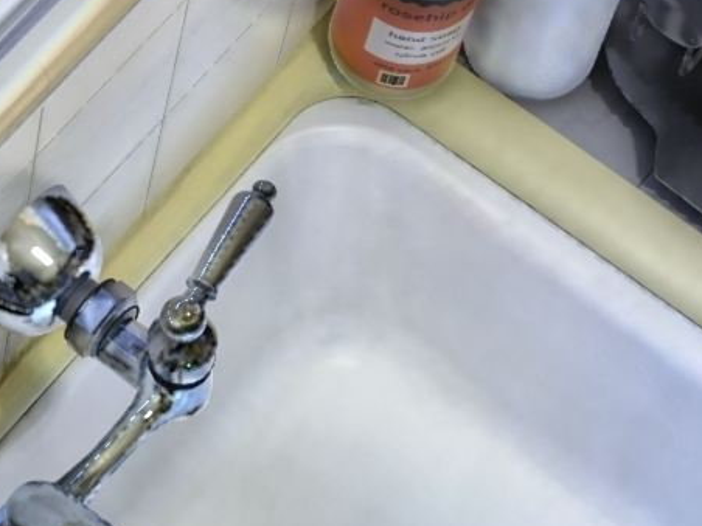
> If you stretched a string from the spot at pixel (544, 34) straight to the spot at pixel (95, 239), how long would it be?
around 0.29 m
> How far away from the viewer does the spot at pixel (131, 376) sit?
around 1.63 m
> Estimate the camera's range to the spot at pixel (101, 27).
around 1.56 m
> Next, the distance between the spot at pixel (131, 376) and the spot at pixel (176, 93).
around 0.16 m
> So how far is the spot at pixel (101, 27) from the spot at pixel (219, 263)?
around 0.11 m
